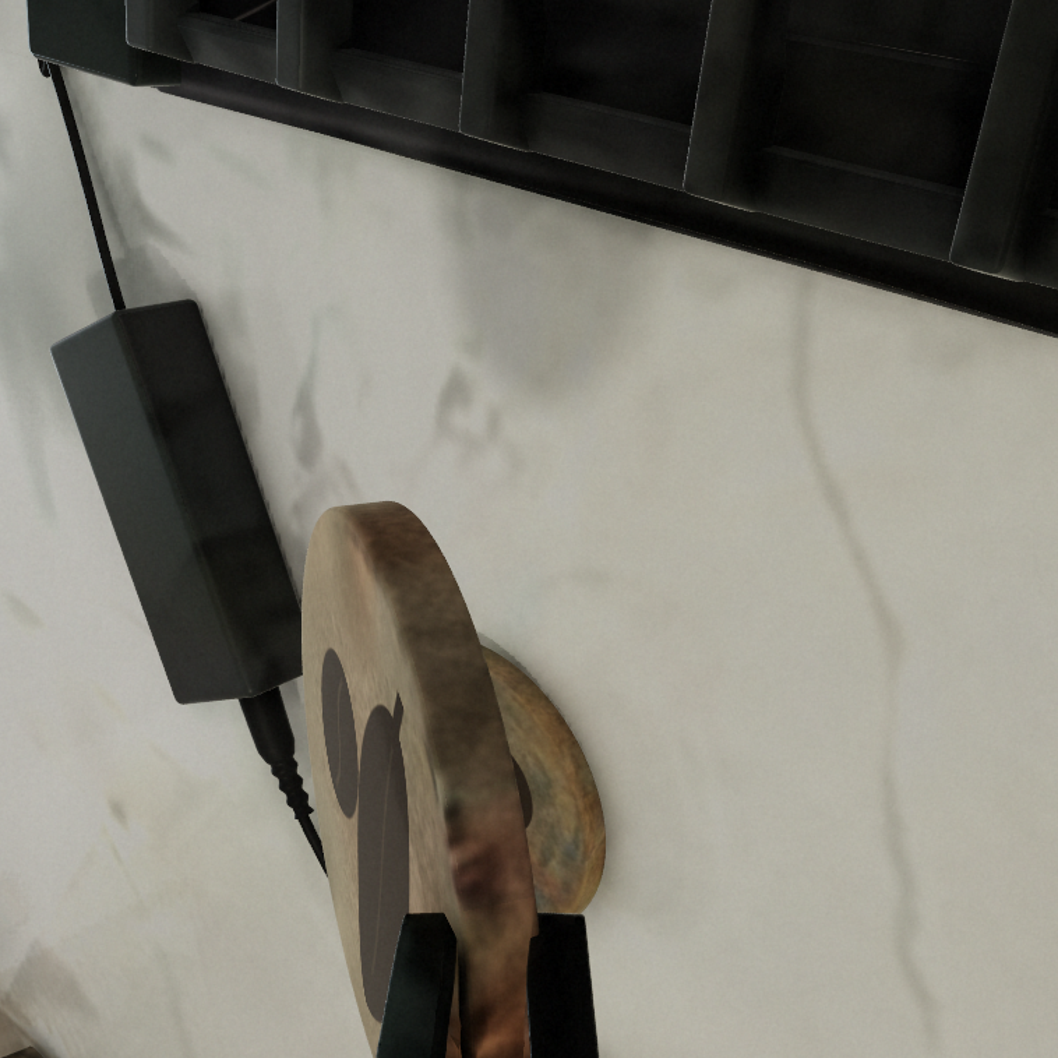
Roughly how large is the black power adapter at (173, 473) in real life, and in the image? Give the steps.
Actual size ≈ 12.5 cm
Opposite edges: (117, 309), (250, 697)
Size in pixels = √((250 - 117)² + (697 - 309)²) = 410 px
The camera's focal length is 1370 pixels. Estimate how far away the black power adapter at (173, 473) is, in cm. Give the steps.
Distance = focal length × actual size / size in pixels = 1370 × 12.5 / 410 = 41.8 cm
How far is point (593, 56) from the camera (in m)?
0.32
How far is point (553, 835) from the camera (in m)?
0.39
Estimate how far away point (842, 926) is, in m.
0.34
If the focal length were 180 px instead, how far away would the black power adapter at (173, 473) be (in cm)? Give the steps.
Distance = focal length × actual size / size in pixels = 180 × 12.5 / 410 = 5.5 cm
